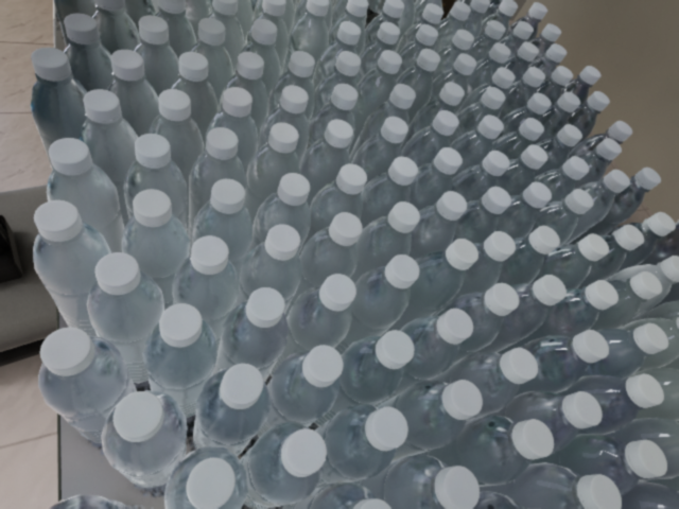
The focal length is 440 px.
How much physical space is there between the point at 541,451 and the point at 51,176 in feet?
1.482

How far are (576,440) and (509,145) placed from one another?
36.7cm

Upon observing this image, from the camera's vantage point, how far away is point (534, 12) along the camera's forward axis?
0.761m

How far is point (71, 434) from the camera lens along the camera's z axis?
1.407 feet

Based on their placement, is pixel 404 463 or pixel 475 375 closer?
pixel 404 463

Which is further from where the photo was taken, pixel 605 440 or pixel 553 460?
pixel 553 460

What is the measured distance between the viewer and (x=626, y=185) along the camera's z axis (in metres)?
0.557

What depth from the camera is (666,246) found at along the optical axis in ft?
1.930

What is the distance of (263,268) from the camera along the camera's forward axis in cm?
38.0

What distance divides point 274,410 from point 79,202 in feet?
0.796

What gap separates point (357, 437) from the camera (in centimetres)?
32.7

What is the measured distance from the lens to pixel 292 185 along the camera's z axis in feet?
1.305

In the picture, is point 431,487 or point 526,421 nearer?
point 431,487

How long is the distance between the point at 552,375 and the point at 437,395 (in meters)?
0.147

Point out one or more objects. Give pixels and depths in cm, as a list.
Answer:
- filled water bottle [295, 462]: 28.0 cm

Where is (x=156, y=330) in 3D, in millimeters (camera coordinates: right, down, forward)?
(-137, 57, 327)

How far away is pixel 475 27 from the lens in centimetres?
72.7

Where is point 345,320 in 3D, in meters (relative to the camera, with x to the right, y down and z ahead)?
(0.005, 0.058, 0.381)
